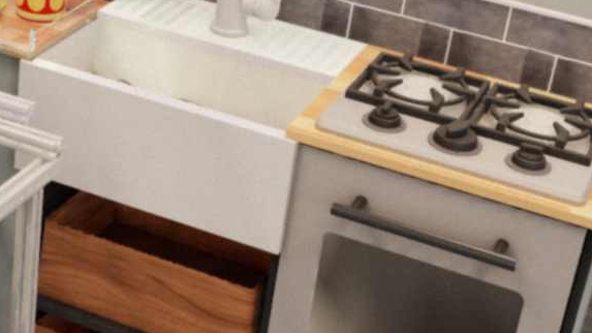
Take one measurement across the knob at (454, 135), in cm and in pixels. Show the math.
True size ≈ 4.6 cm
Endpoints: (433, 135), (477, 135)
Apparent size = 477 − 433 = 44 px
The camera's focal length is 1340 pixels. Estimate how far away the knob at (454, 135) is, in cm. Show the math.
Distance = focal length × true size ÷ apparent size = 1340 × 4.6 ÷ 44 = 140.1 cm
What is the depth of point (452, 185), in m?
1.378
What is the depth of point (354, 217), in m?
1.399
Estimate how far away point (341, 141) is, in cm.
142.1
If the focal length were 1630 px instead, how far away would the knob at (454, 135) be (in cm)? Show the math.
Distance = focal length × true size ÷ apparent size = 1630 × 4.6 ÷ 44 = 170.4 cm
